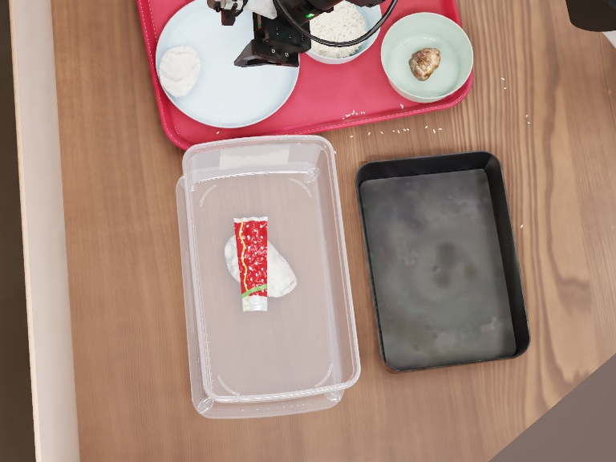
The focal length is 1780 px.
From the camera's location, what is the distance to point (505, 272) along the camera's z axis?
2.256m

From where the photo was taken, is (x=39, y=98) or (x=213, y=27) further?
(x=213, y=27)

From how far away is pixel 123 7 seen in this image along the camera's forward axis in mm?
2327

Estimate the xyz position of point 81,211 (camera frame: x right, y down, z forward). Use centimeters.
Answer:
(-28.6, -2.5, 224.4)

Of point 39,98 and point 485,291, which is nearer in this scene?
point 39,98

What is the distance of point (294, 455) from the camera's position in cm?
217.5

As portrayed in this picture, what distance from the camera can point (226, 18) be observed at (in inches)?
80.45

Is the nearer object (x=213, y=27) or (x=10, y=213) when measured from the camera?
(x=213, y=27)

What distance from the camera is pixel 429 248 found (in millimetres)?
2260

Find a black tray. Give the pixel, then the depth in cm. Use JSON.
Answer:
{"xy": [466, 249], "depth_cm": 226.2}

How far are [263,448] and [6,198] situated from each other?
1.028 metres

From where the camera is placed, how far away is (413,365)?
221.5 centimetres

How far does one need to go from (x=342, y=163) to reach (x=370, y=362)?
0.865 feet

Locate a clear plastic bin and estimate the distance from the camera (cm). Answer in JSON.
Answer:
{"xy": [246, 348], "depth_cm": 219.7}

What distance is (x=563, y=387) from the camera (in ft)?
7.298

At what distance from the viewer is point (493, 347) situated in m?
2.228

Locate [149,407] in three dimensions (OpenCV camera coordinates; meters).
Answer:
(-0.194, 0.216, 2.179)

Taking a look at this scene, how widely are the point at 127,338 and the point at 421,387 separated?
0.370 metres

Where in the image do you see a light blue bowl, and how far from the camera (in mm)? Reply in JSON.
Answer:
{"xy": [361, 48], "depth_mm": 2323}

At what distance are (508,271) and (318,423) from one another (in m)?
0.310
